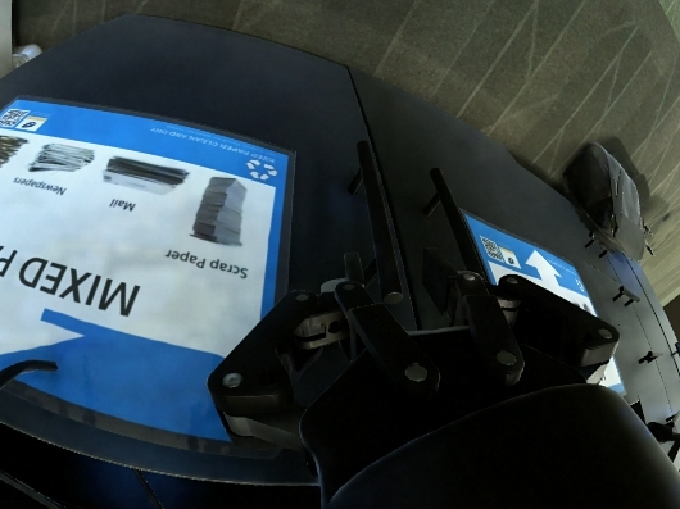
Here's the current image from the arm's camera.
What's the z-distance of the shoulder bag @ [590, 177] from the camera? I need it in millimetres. 704
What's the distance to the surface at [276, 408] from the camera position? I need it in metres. 0.076
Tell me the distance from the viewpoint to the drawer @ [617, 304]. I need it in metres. 0.480
